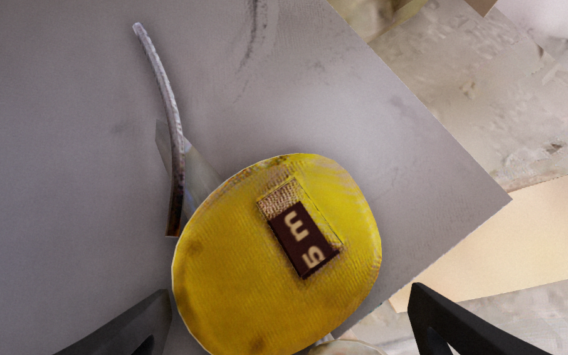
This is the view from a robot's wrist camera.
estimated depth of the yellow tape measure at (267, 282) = 105 millimetres.
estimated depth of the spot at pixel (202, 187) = 142 millimetres.
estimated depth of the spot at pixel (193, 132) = 155 millimetres.
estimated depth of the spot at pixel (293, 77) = 168 millimetres.
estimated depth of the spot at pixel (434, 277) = 577 millimetres.
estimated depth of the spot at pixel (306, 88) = 167 millimetres.
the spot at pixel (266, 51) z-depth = 169 millimetres.
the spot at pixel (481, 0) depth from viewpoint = 773 millimetres.
